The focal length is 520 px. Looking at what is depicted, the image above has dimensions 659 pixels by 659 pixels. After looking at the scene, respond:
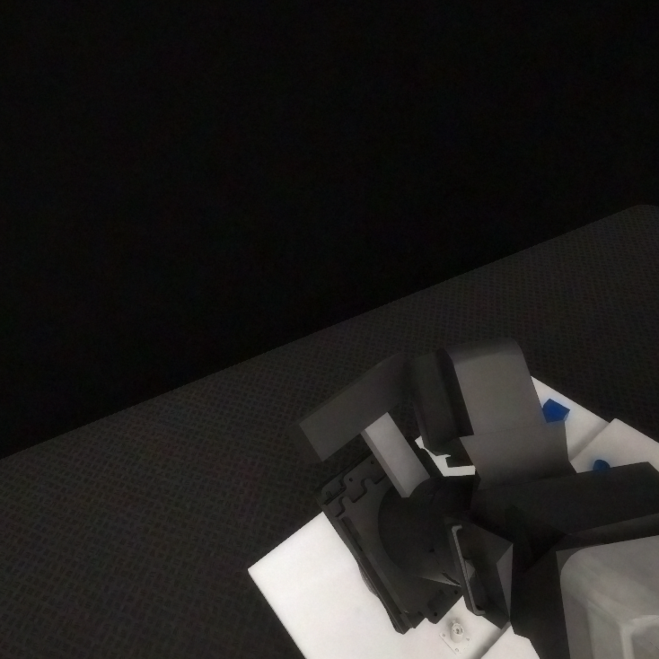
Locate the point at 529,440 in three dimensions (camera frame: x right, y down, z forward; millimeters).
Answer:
(87, 49, 260)

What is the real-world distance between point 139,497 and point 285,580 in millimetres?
174

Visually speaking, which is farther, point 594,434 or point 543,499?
point 594,434

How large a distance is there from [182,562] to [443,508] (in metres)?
0.301

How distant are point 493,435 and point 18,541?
479 mm

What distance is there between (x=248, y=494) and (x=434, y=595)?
235mm

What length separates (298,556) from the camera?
49.0cm

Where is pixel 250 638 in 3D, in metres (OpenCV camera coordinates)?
(-0.070, 0.250, 0.446)

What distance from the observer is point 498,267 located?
82.6 centimetres

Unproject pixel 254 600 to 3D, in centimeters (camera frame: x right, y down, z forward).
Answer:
(-7.0, 23.1, 46.8)

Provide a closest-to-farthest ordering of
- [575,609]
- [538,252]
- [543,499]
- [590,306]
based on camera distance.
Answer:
[575,609], [543,499], [590,306], [538,252]

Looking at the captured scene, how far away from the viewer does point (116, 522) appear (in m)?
0.513

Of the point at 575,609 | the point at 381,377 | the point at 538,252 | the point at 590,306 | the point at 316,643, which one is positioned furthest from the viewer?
the point at 538,252

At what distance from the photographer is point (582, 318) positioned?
2.421 feet

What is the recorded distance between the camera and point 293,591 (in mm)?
468

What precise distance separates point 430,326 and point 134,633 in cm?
48.7

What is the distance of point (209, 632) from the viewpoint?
0.448 m

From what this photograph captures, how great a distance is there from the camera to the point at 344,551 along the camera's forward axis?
1.622 ft

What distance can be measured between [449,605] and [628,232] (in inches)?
29.03

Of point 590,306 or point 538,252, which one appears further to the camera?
point 538,252

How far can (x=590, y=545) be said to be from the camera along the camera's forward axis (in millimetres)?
177

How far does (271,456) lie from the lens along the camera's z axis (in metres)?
0.573

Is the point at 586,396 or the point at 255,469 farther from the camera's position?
the point at 586,396
